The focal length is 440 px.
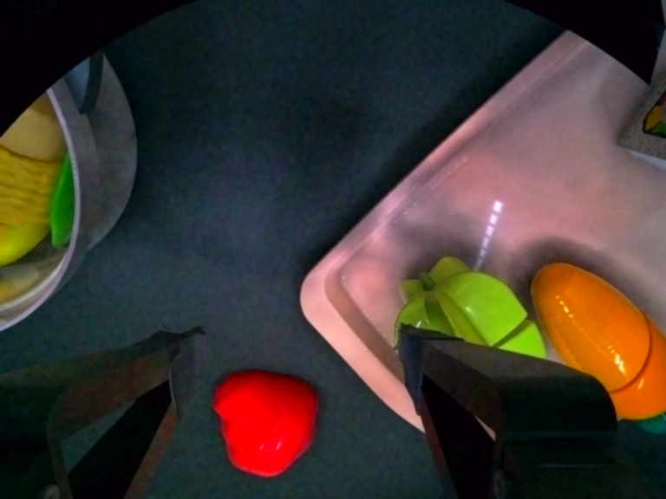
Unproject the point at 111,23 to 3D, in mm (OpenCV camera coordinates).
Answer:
(-8, -8, 15)

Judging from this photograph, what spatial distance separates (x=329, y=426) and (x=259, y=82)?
164 mm

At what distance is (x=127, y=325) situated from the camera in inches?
7.92

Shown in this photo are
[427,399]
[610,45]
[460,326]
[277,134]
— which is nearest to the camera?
[610,45]

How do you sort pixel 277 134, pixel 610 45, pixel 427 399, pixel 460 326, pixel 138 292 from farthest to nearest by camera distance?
pixel 138 292
pixel 277 134
pixel 460 326
pixel 427 399
pixel 610 45

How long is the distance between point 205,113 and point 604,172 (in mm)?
154

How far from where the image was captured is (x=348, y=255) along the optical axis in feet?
0.579

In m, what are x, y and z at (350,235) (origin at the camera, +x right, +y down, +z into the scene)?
(0.007, -0.005, 0.169)

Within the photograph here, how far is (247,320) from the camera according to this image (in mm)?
199

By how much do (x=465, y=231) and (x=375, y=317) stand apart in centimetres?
5.3

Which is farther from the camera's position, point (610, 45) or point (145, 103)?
point (145, 103)

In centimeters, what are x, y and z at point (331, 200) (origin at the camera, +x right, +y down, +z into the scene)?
(-0.1, -2.0, 17.8)

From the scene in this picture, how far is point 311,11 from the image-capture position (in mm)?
152

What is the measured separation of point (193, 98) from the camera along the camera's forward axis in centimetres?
16.3

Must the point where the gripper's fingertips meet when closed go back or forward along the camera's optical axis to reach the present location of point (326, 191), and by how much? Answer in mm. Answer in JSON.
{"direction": "forward", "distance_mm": 21}

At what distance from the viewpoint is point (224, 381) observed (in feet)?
0.698

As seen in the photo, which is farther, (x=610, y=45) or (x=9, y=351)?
(x=9, y=351)

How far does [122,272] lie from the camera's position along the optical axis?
19.1 centimetres

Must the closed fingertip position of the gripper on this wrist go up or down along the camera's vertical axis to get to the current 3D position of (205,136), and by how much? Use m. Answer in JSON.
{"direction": "up", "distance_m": 0.074}

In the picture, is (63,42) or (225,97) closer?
(63,42)

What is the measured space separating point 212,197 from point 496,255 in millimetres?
119

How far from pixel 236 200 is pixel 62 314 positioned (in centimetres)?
9.8

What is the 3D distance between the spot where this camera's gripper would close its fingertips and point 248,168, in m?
0.068

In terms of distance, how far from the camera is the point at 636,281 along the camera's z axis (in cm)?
18.8

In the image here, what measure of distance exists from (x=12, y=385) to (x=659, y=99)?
0.661 feet

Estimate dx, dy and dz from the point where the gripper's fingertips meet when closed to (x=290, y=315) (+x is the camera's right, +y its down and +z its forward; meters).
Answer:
(-0.008, -0.001, 0.043)

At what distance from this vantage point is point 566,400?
0.250ft
